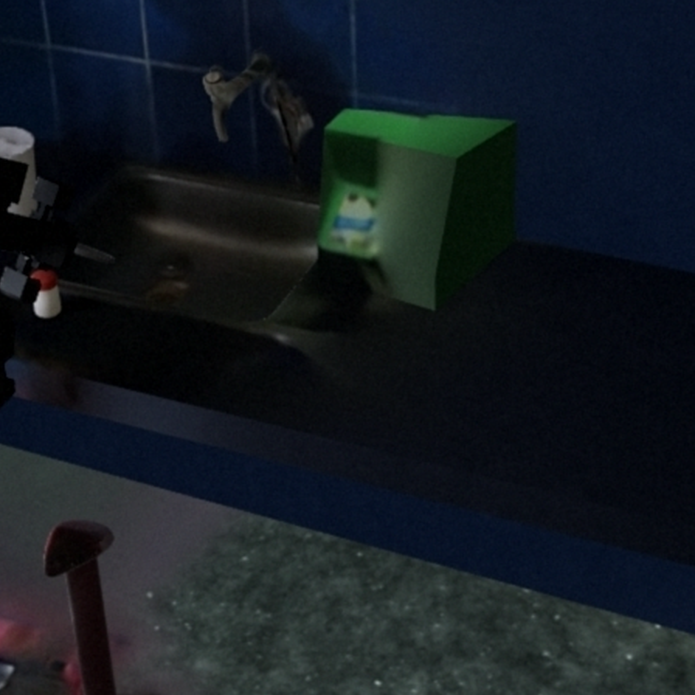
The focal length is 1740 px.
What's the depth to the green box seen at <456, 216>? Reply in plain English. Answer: The green box seen at <456, 216> lies at roughly 9.0 feet from the camera.
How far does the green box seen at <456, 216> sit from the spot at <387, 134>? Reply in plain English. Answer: A straight line from the spot at <387, 134> to the green box seen at <456, 216> would be 0.6 feet long.
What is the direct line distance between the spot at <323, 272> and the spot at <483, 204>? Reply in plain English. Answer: As the crow flies, the spot at <323, 272> to the spot at <483, 204> is 0.9 feet.
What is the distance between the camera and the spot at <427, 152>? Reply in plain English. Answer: The depth of the spot at <427, 152> is 8.9 feet.
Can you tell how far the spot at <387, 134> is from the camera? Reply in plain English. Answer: The photo places the spot at <387, 134> at a depth of 9.1 feet.
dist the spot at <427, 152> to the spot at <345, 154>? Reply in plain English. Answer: Measured point to point, the spot at <427, 152> and the spot at <345, 154> are 0.5 feet apart.
